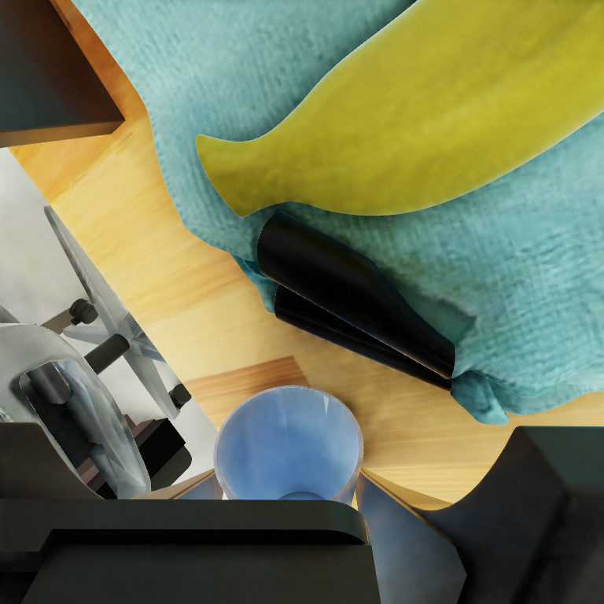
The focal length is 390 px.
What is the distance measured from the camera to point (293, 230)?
0.087 metres

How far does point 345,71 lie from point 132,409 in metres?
1.522

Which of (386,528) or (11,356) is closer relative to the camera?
(386,528)

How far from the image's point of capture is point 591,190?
0.256 ft

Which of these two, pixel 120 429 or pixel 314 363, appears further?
pixel 120 429

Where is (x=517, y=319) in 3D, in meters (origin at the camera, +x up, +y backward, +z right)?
(-0.004, -0.084, 0.046)

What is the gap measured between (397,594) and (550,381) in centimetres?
6.5

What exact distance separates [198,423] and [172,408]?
198mm

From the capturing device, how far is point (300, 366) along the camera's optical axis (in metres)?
0.145

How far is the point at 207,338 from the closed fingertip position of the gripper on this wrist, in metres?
0.063

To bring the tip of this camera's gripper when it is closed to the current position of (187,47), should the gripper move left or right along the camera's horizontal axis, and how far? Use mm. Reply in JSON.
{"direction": "left", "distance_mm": 22}

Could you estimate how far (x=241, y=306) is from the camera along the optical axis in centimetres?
14.1

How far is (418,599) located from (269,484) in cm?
9.6

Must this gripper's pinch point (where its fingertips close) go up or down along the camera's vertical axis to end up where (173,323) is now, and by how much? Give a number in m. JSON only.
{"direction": "up", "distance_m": 0.059}

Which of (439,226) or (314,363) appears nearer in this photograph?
(439,226)

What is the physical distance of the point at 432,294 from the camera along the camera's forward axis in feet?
0.276

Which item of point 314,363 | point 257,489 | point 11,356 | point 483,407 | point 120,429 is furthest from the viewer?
point 120,429

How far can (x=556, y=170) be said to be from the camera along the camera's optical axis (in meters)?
0.077

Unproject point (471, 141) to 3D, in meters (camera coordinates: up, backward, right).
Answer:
(0.022, -0.055, 0.024)

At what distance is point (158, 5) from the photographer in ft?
0.285

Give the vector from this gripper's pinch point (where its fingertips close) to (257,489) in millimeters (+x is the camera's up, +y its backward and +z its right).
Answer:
(-10, -11, -14)

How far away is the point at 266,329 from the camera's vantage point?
14.2 cm

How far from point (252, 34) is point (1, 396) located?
54.8cm

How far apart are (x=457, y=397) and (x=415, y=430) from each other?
4.6cm

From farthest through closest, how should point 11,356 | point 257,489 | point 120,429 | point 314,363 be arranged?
point 120,429
point 11,356
point 257,489
point 314,363

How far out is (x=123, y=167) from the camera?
12.9cm

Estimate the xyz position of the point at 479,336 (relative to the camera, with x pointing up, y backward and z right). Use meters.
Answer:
(-0.007, -0.084, 0.038)
